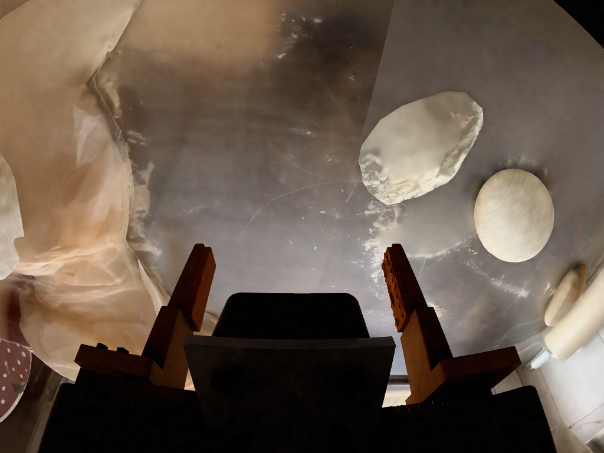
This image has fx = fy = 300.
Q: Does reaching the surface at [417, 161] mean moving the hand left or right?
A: right
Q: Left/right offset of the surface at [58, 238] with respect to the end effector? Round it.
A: left: 0.23 m
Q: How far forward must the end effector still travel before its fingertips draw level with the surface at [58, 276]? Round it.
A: 0.09 m
